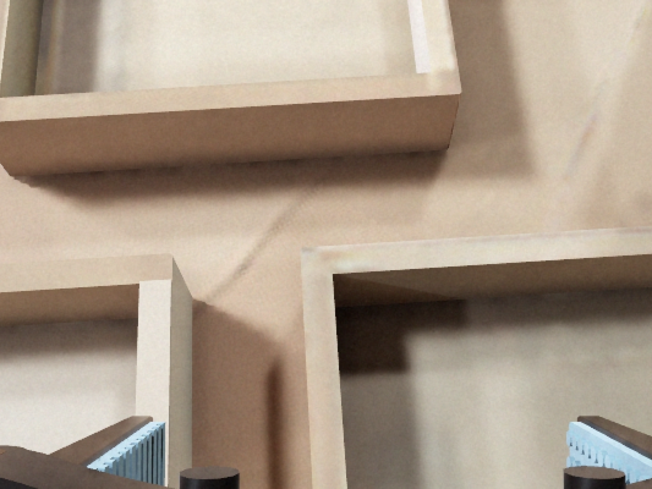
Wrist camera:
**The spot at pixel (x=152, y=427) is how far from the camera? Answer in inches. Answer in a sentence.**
The range from the camera to the spot at pixel (x=152, y=427) is 6.5 in.

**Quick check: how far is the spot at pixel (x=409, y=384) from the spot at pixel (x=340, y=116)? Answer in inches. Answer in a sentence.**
The distance from the spot at pixel (x=409, y=384) to the spot at pixel (x=340, y=116) is 4.0 in.

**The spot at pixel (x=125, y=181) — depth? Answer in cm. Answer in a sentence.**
From the viewpoint of this photo, the spot at pixel (x=125, y=181) is 33.3 cm away.

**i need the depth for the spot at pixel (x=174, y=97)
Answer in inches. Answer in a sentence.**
From where the picture was taken, the spot at pixel (x=174, y=97) is about 11.8 in away.

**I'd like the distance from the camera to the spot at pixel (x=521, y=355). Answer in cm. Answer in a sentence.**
From where the picture was taken, the spot at pixel (x=521, y=355) is about 29.3 cm away.

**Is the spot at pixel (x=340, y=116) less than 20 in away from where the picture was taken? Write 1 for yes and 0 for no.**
1

